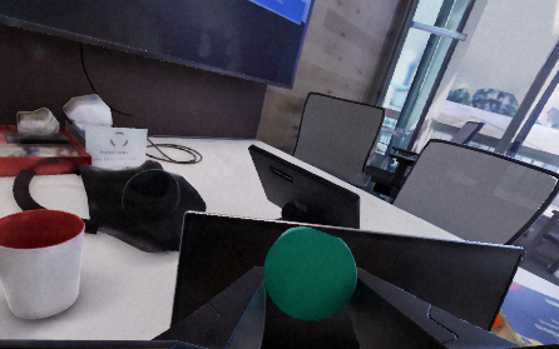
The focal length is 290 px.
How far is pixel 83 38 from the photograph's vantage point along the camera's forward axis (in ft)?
2.67

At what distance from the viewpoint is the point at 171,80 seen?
1.13 metres

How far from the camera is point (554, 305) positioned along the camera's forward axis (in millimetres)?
571

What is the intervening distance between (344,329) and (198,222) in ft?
0.56

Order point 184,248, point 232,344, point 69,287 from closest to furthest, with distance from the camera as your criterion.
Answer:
point 232,344 < point 184,248 < point 69,287

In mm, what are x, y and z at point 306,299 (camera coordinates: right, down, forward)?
(8, 39, 86)

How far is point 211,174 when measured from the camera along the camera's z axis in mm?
926

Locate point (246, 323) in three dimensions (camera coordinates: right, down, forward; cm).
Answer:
(-0.8, 3.5, 6.3)

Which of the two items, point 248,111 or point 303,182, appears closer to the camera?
point 303,182

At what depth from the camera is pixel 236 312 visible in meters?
0.06

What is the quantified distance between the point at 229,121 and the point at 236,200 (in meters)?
0.70

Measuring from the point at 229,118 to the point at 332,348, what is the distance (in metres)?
1.24

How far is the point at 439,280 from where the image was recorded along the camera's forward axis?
0.27 meters

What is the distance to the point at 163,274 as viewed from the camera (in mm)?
451

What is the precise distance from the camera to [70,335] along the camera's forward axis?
319mm

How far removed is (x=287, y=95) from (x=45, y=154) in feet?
4.82

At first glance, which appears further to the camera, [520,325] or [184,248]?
[520,325]

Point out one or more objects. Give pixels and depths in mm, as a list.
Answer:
- green cylinder (301, 259): 88 mm
- red tray (49, 165): 662 mm
- white mug (34, 244): 361 mm
